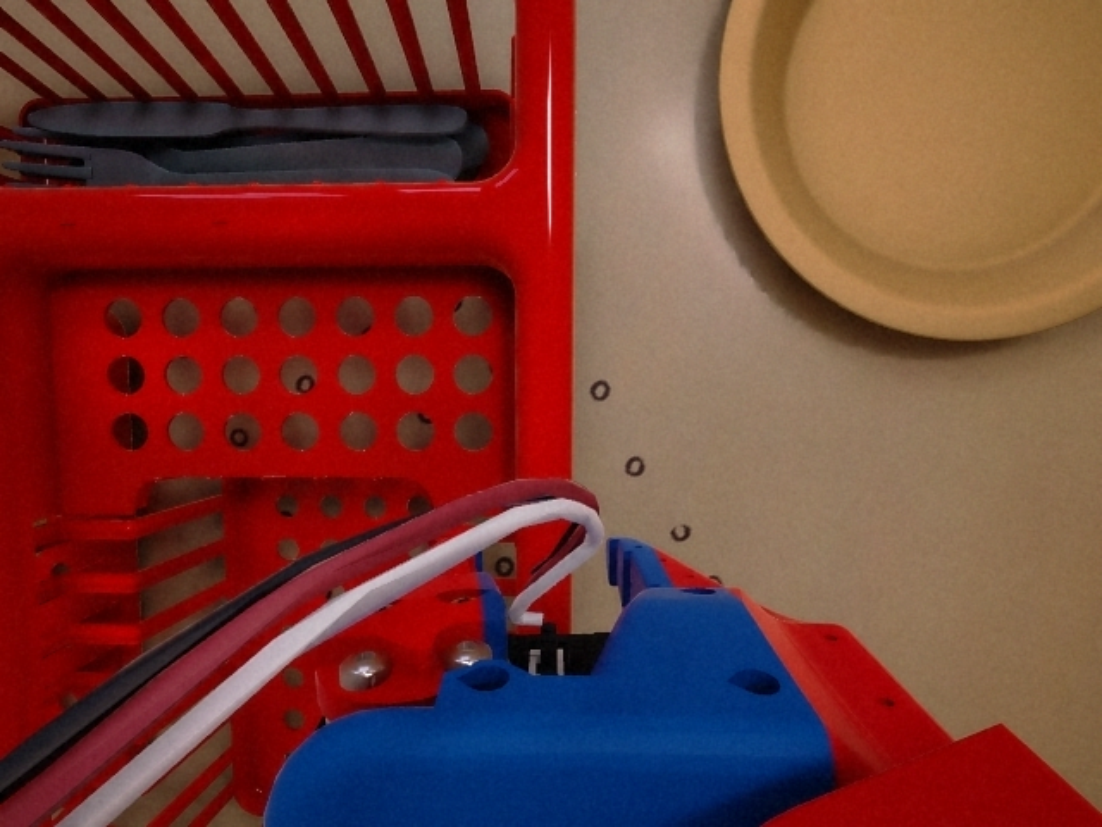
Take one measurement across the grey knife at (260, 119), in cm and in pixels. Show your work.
True span ≈ 14.1 cm
Opposite edges: (27, 119), (467, 119)
Span in pixels = 467 − 27 = 440 px
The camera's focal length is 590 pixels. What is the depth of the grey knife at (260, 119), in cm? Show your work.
Distance from the camera = focal length × true span / span in pixels = 590 × 14.1 / 440 = 18.9 cm
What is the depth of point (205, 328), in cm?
16.1
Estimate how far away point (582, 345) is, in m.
0.209
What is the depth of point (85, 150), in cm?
19.0
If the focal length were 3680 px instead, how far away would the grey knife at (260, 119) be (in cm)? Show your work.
Distance from the camera = focal length × true span / span in pixels = 3680 × 14.1 / 440 = 117.9 cm
